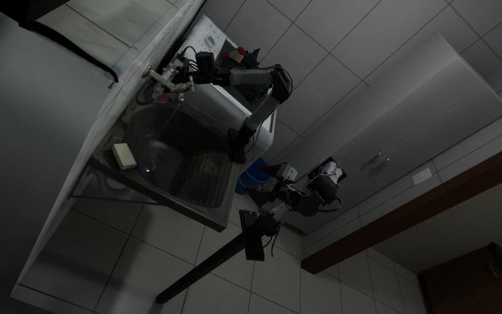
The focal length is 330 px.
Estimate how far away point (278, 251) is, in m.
2.609
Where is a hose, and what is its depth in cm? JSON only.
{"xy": [150, 101], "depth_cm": 121.3}
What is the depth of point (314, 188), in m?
0.960
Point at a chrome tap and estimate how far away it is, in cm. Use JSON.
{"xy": [160, 79], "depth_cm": 113.8}
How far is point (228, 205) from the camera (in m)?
1.335
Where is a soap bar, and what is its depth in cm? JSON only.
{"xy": [123, 148], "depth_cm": 113.1}
